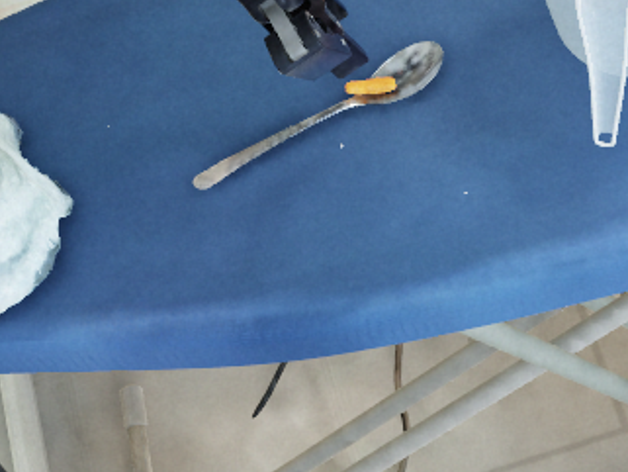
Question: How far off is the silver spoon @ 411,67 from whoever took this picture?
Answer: Approximately 1.0 m.

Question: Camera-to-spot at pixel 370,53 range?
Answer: Roughly 1.0 m.

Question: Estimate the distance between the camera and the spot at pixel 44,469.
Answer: That's 1.9 m.

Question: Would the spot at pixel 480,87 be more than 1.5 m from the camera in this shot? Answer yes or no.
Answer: no

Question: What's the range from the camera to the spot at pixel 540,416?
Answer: 1.8 m.

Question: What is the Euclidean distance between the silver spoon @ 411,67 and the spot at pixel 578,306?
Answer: Approximately 0.9 m.

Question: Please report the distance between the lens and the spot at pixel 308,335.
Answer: It's 0.9 m away.

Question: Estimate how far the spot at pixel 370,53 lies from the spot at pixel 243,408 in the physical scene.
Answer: The distance is about 1.0 m.

